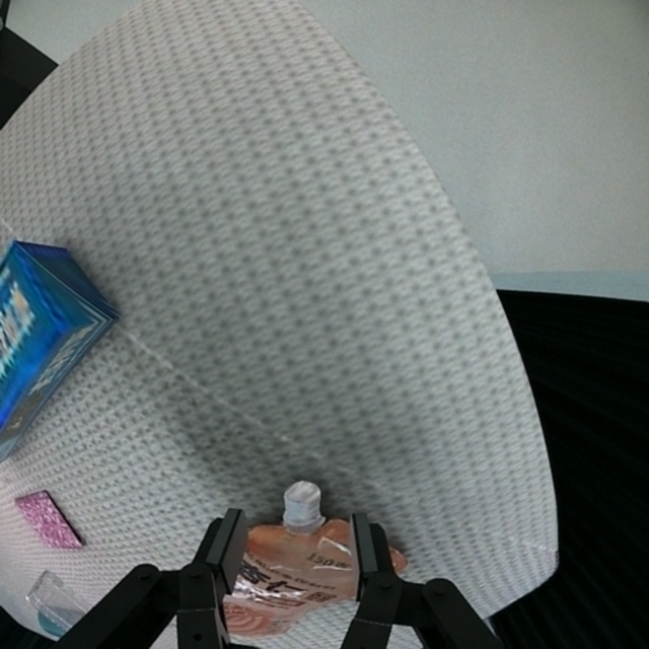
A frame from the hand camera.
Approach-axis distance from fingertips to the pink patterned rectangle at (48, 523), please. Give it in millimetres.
The pink patterned rectangle at (48, 523): 36 millimetres.
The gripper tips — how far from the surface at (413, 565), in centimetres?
Something like 11.7 centimetres.
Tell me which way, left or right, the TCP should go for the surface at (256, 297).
It's left for the surface at (256, 297).
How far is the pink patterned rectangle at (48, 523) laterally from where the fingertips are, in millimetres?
Approximately 244 millimetres to the left.
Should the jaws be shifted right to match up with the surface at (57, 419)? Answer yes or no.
no
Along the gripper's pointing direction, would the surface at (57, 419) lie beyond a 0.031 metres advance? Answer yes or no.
yes
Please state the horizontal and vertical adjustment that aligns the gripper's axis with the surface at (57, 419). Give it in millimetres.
Go 176 millimetres to the left and 21 millimetres up.
